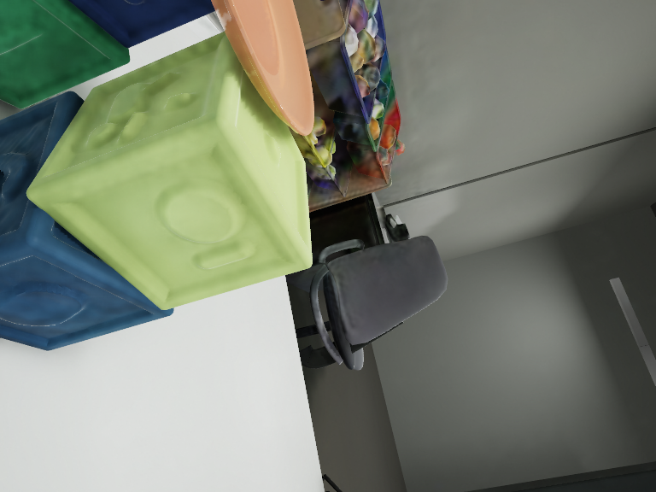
Of the orange plate at column 245, row 21 and the light green block at column 199, row 150, which has the smaller depth? Answer in a sentence.
I'd say the light green block.
Of the surface at column 506, row 67 and the surface at column 203, row 306, which has the smaller depth? Answer in a sentence.
I'd say the surface at column 203, row 306.
Of the surface at column 555, row 47 and the surface at column 233, row 21, which has the smaller depth? Answer in a sentence.
I'd say the surface at column 233, row 21.
Of the chair at column 354, row 313 and the surface at column 209, row 249, which has the smaller depth? Answer in a sentence.
I'd say the surface at column 209, row 249.
Of the surface at column 177, row 410 and the surface at column 199, row 110, which has the smaller depth? Answer in a sentence.
I'd say the surface at column 199, row 110.
Now find how far the surface at column 199, row 110 is from the surface at column 203, row 306. Tell me briefly.
Roughly 18.2 cm in a straight line.
The orange plate at column 245, row 21 is how far from the light green block at column 199, row 150? Tell me briefly.
roughly 5.0 cm
